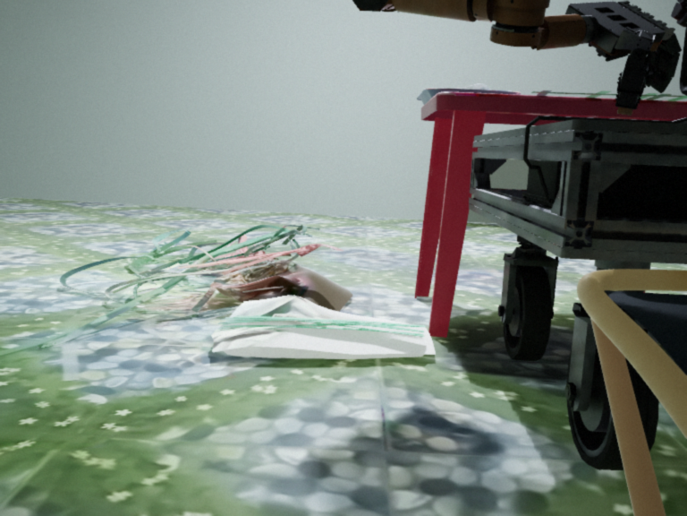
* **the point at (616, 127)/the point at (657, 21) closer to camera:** the point at (616, 127)
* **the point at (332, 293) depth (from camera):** 156.7 cm
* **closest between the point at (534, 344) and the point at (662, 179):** the point at (662, 179)
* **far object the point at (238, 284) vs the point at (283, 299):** the point at (238, 284)
